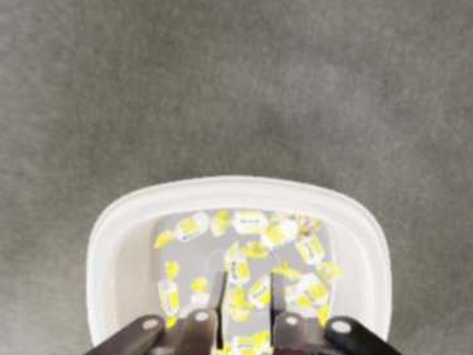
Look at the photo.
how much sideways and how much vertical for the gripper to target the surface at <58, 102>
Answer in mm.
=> 121 mm left / 92 mm up
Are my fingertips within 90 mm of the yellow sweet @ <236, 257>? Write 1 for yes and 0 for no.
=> 1
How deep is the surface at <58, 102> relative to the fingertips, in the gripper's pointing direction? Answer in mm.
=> 65 mm
